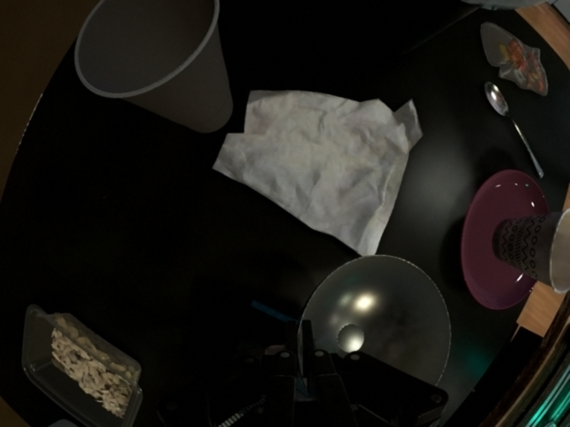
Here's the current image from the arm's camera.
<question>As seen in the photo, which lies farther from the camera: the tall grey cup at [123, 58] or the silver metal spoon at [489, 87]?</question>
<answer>the silver metal spoon</answer>
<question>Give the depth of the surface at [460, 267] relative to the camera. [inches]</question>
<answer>12.2 in</answer>
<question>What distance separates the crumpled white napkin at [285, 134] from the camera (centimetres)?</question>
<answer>29.9 cm</answer>
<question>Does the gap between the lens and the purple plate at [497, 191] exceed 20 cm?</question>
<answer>yes</answer>
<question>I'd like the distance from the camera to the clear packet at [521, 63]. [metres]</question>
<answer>0.278 m</answer>
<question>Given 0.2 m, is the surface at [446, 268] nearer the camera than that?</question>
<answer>no</answer>
